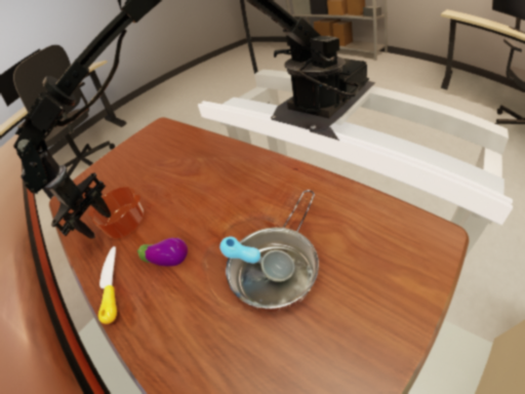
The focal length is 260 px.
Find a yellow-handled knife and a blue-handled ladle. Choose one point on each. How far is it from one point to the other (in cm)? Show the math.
Yellow-handled knife: pixel (107, 274), depth: about 32.2 cm
Blue-handled ladle: pixel (276, 270), depth: about 29.2 cm
Offset across the image: about 23.9 cm
Depth offset = 32.2 - 29.2 = 3.0 cm
Straight-line distance = sqrt(offset across the image^2 + depth offset^2) = sqrt(23.9^2 + 3.0^2) = 24.1 cm
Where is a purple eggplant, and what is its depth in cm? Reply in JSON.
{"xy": [170, 255], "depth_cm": 31.6}
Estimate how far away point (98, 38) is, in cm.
21.4
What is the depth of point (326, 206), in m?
0.35
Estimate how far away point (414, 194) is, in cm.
119.9
